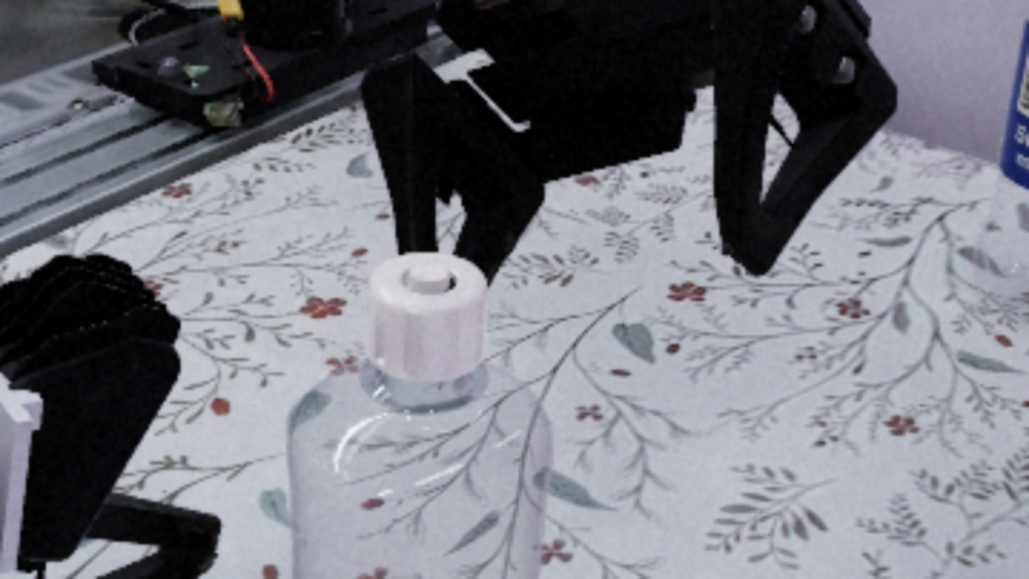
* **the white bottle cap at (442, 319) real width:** 2.7 centimetres
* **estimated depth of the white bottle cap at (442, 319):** 36.6 centimetres
